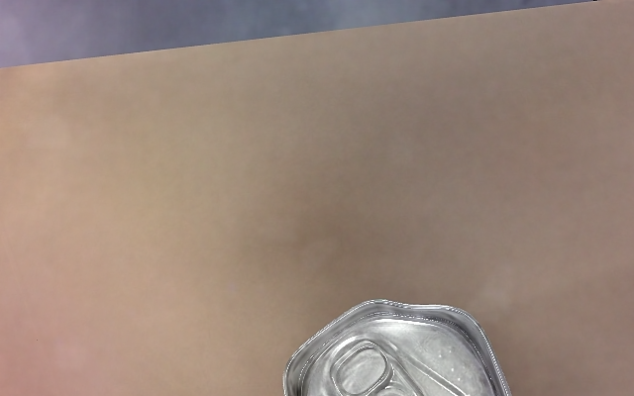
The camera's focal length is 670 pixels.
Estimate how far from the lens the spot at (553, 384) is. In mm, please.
262 millimetres.
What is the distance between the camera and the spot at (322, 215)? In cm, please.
29.5 centimetres.
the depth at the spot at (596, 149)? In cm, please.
28.8 centimetres.
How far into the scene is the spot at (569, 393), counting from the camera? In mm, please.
261 millimetres.
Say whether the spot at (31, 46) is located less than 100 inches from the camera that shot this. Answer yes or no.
Yes.
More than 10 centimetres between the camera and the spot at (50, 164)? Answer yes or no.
Yes.
